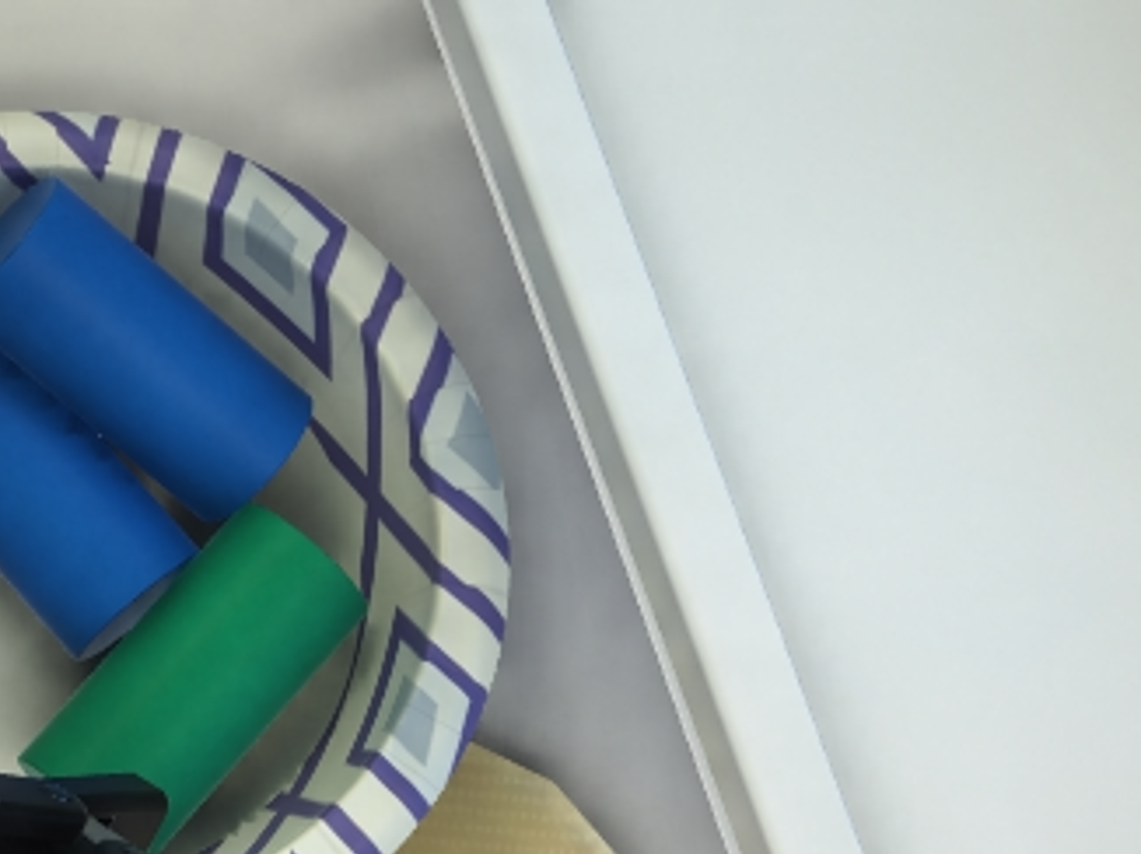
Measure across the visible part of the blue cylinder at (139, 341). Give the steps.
Real span ≈ 2.8 cm
Edge pixels: (77, 415), (185, 289)
Span in the image = sqrt((185 - 77)^2 + (415 - 289)^2) = 166 px
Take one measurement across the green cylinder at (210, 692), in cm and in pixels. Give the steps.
Real span ≈ 2.8 cm
Edge pixels: (134, 626), (258, 735)
Span in the image = sqrt((258 - 134)^2 + (735 - 626)^2) = 165 px
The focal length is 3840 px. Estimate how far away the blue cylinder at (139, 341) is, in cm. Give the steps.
Depth = focal length * real span / span in the image = 3840 * 2.8 / 166 = 64.8 cm
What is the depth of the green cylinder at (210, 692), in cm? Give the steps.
Depth = focal length * real span / span in the image = 3840 * 2.8 / 165 = 65.2 cm
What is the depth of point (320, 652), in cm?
64.4
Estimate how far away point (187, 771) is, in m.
0.63
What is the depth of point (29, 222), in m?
0.63
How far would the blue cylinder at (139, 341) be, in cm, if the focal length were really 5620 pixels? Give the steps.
Depth = focal length * real span / span in the image = 5620 * 2.8 / 166 = 94.8 cm
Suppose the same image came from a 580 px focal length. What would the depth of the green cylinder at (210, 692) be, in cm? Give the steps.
Depth = focal length * real span / span in the image = 580 * 2.8 / 165 = 9.8 cm
